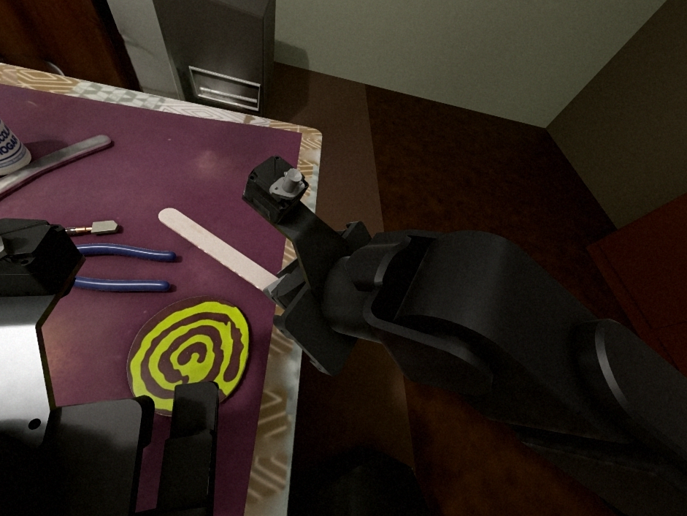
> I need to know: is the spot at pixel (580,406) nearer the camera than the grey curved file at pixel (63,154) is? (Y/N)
Y
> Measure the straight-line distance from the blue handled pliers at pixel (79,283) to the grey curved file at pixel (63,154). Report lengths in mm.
Around 209 mm, point to point.
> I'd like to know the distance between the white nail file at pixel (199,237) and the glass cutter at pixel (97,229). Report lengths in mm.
Best guess: 137 mm.
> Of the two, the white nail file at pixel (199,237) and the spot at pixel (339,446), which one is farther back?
The spot at pixel (339,446) is the farther one.
